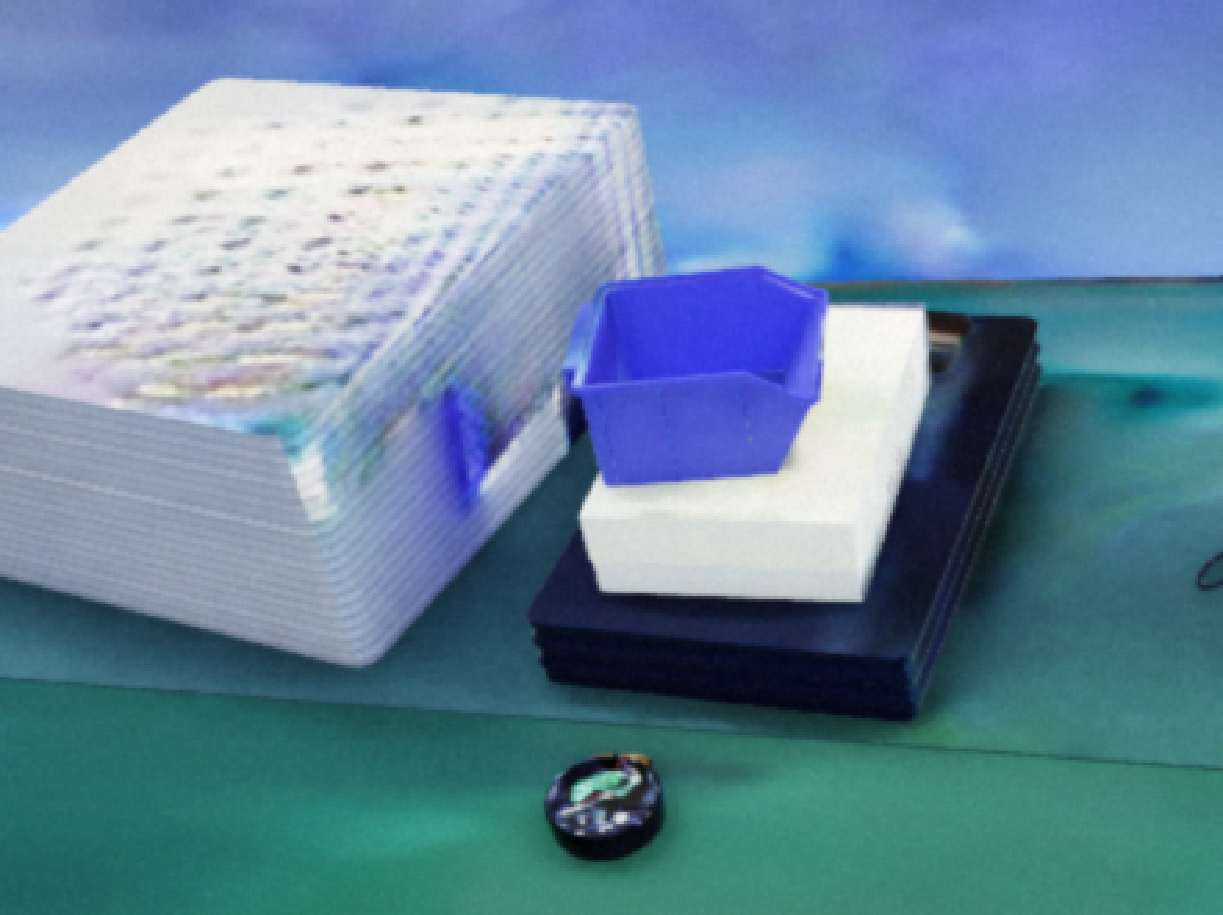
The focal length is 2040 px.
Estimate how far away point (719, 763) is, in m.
0.997
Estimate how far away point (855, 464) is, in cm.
100.5
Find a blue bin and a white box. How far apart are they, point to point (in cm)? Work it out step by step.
Blue bin: at (678, 406), depth ≈ 99.6 cm
White box: at (863, 458), depth ≈ 100.8 cm
Offset across the image ≈ 9.6 cm
Depth offset = 100.8 − 99.6 = 1.2 cm
Total distance = √(offset across the image² + depth offset²) = √(9.6² + 1.2²) = 9.7 cm
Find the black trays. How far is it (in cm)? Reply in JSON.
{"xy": [816, 672], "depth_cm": 98.8}
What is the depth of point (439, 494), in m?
1.136
